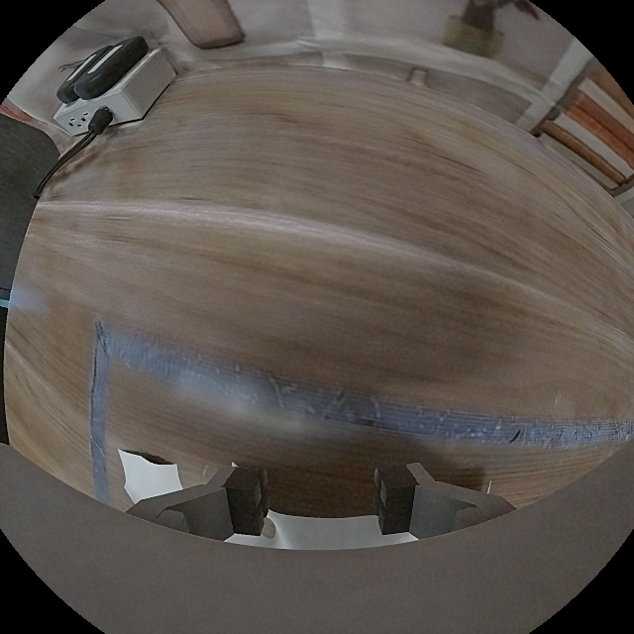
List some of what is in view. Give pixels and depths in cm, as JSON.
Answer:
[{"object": "white power strip", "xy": [149, 75], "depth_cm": 13.3}]

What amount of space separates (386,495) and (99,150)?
0.340m

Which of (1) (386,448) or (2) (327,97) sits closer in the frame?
(1) (386,448)

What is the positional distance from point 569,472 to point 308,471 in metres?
0.232

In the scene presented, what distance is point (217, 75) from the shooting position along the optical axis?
163mm

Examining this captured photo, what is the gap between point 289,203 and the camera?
147 mm

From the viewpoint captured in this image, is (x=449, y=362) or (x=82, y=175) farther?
(x=82, y=175)

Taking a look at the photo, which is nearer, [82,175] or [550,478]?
[550,478]

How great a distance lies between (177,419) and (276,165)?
6.83 inches

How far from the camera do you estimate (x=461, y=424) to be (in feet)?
0.438

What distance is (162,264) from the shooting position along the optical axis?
0.484ft

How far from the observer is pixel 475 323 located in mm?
138

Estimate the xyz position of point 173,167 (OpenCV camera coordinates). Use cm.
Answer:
(-10.7, -11.1, 15.4)

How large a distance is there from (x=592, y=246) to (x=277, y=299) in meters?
0.281

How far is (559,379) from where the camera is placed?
13.2cm

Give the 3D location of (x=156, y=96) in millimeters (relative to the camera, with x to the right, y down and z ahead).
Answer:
(-158, -216, 157)

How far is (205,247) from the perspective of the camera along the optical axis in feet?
0.482

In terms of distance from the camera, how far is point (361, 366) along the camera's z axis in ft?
0.455
